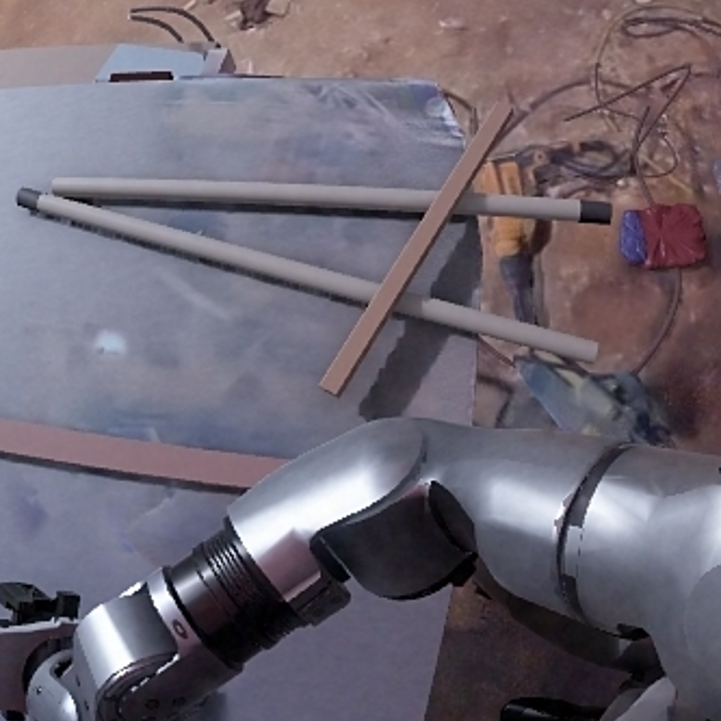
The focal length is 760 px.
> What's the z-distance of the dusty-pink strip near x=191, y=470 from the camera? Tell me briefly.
501 mm from the camera.
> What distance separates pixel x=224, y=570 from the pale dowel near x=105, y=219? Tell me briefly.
338 mm or so.
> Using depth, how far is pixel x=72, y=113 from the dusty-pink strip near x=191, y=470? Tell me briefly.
I get 332 mm.
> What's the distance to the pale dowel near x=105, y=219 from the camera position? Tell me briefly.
552 mm, roughly.
